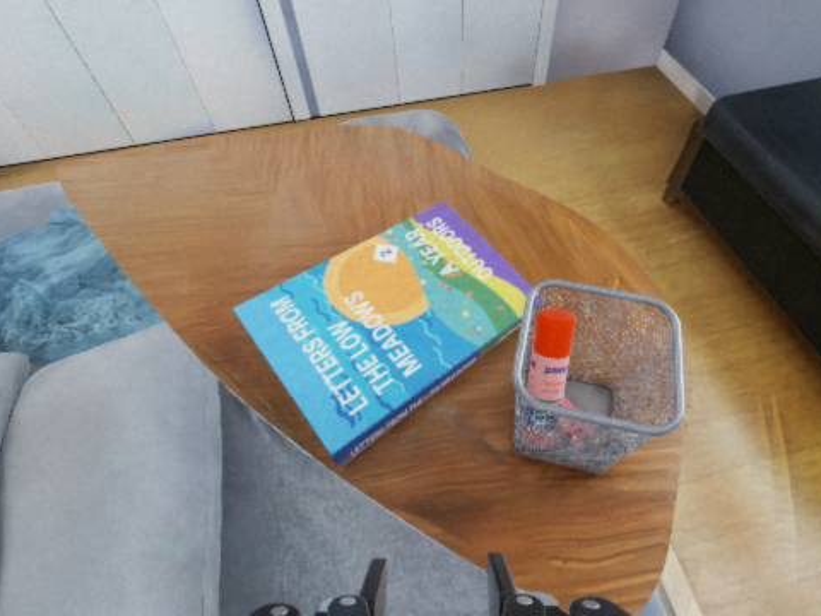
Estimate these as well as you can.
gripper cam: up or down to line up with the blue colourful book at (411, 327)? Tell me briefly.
Direction: up.
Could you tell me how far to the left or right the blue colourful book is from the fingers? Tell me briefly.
1.9 cm to the left, roughly.
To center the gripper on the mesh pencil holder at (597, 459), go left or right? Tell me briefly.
Looks like right.
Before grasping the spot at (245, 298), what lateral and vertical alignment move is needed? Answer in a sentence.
Slide 19.1 cm to the left and 14.8 cm up.
